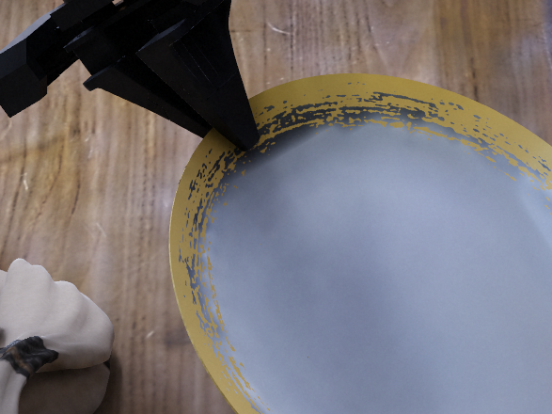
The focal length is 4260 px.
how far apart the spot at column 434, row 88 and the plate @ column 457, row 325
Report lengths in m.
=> About 0.13 meters.
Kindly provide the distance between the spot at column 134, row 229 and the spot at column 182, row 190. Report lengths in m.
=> Best guess: 0.25 meters.
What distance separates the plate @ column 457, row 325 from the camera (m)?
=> The plate @ column 457, row 325 sits about 1.98 meters away.
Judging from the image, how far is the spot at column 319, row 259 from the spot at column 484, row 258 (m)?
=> roughly 0.09 meters
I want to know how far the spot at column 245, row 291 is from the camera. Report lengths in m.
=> It's 1.94 meters away.
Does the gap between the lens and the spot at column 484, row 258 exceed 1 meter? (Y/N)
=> Y
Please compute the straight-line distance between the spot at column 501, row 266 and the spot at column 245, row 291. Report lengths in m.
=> About 0.14 meters apart.
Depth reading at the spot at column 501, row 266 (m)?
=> Its depth is about 2.01 meters.
